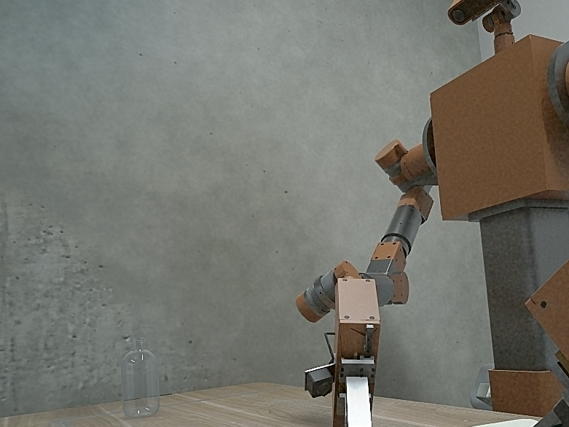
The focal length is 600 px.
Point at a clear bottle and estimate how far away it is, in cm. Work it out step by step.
Location: (139, 379)
Edge pixels: (138, 338), (141, 416)
Size in the image = sqrt((141 - 138)**2 + (416 - 338)**2) = 78 px
Actual size ~ 13.8 cm
Distance = focal length * actual size / size in the image = 600 * 13.8 / 78 = 106.2 cm
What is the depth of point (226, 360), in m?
1.509
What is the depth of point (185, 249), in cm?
149.1
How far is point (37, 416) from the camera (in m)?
1.212
